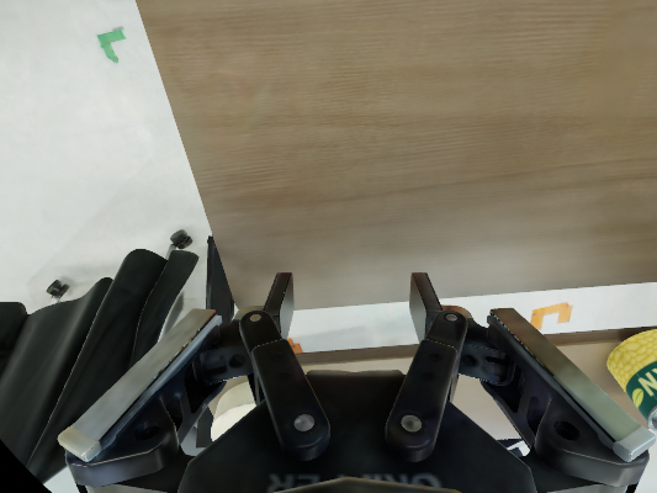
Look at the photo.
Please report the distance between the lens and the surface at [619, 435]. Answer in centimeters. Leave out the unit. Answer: 8.4
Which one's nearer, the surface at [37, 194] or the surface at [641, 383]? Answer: surface at [641, 383]
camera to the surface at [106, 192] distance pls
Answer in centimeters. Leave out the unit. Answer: 117.8
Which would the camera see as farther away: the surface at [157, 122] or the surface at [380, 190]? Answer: surface at [157, 122]
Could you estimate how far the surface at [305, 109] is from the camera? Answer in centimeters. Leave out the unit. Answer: 33.5
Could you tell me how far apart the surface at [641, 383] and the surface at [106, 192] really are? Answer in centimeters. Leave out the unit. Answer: 131.5
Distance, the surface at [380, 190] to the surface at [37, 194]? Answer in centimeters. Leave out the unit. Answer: 124.5
